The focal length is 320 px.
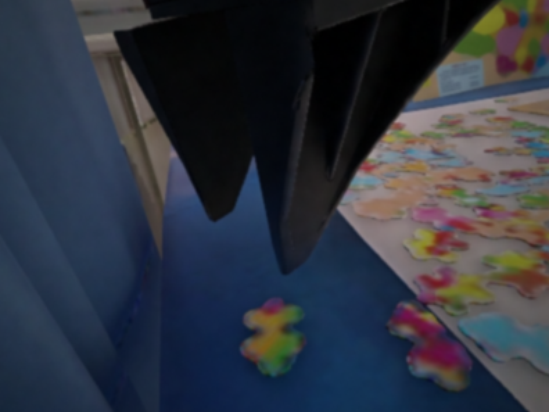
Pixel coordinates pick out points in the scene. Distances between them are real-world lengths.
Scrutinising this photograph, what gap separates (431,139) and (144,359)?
1.135 ft

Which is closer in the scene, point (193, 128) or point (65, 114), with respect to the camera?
point (193, 128)

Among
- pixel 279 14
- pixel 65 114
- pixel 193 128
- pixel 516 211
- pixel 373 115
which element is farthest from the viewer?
pixel 516 211

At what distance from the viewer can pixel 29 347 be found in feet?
0.23

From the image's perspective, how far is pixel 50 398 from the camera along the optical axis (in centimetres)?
7.6

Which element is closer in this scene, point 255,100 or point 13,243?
point 255,100

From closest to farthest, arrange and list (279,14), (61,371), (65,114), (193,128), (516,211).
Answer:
1. (279,14)
2. (61,371)
3. (193,128)
4. (65,114)
5. (516,211)

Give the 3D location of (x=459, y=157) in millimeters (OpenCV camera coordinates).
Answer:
(173, -44, 295)

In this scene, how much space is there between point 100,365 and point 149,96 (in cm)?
11.8

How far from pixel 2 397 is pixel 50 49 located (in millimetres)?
141

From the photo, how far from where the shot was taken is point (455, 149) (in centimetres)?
31.6

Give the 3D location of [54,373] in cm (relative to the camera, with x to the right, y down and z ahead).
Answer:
(-5.5, 4.2, 7.8)

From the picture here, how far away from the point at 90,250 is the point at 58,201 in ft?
0.10

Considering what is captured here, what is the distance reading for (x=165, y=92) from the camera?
113 millimetres

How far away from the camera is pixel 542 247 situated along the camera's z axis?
0.544 ft

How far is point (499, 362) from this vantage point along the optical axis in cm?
11.2

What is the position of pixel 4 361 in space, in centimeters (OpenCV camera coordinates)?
(-5.7, 3.3, 6.6)

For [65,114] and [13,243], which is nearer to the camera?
[13,243]

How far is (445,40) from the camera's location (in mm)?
93

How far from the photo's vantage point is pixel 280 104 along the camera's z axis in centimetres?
6.4

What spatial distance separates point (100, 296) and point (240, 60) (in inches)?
6.06

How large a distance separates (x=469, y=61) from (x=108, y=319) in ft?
2.23

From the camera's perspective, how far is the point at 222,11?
0.387 ft
